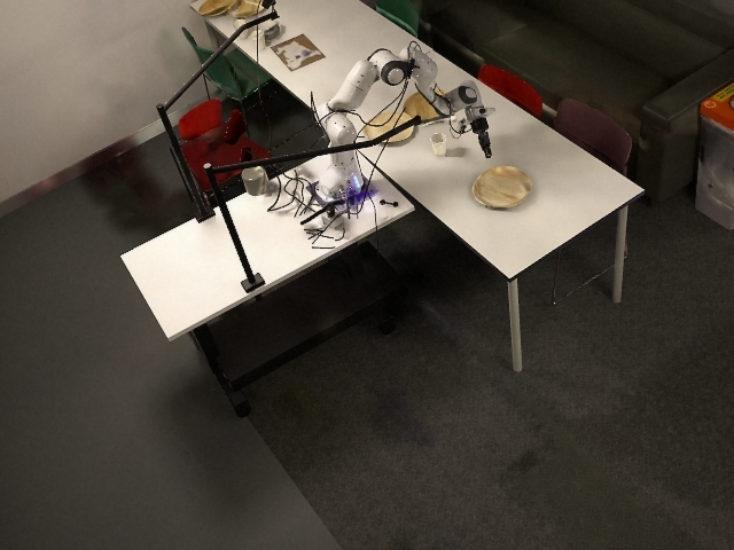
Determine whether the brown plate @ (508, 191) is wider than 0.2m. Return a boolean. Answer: true
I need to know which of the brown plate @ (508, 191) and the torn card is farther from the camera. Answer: I think the torn card.
